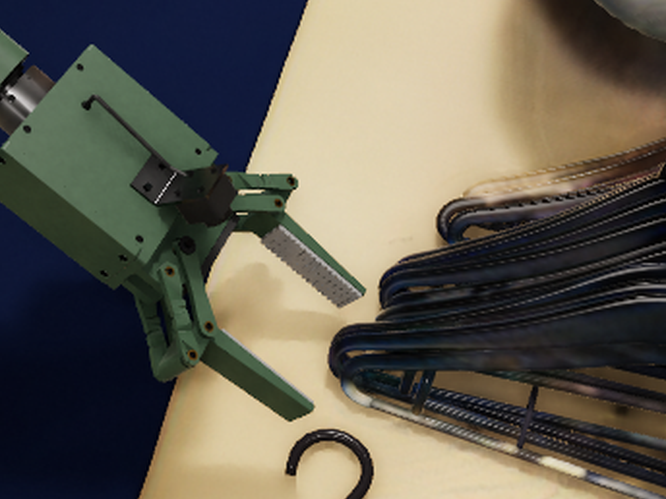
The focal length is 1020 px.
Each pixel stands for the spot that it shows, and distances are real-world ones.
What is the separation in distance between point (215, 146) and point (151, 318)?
7.07 inches

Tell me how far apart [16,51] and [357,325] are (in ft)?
0.826

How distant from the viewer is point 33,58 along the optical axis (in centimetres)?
72.2

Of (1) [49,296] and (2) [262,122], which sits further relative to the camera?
(2) [262,122]

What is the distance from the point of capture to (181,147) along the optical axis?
0.563m

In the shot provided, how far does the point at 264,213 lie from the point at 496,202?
0.158 m

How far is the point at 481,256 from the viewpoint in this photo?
0.621 meters

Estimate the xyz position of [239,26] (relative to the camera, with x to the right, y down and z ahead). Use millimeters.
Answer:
(-68, -161, 735)

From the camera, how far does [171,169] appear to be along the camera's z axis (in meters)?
0.546

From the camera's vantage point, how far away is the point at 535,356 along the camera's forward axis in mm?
590

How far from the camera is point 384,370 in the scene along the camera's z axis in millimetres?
610

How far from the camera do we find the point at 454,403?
0.614 meters

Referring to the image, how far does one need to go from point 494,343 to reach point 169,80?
11.68 inches

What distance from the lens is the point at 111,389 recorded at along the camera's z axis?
61.6cm

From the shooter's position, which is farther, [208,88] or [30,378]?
[208,88]

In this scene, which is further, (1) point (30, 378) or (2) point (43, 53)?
(2) point (43, 53)

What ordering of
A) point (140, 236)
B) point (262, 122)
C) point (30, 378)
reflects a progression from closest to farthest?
point (140, 236) → point (30, 378) → point (262, 122)

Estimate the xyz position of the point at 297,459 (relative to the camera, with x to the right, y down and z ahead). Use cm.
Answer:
(-2.1, 12.3, 59.7)

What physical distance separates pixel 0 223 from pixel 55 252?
0.044m

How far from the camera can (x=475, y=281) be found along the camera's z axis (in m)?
0.620

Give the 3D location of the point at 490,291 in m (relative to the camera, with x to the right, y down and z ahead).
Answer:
(0.094, 0.025, 0.614)

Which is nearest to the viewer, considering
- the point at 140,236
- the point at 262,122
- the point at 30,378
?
the point at 140,236

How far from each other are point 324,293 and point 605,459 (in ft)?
0.619
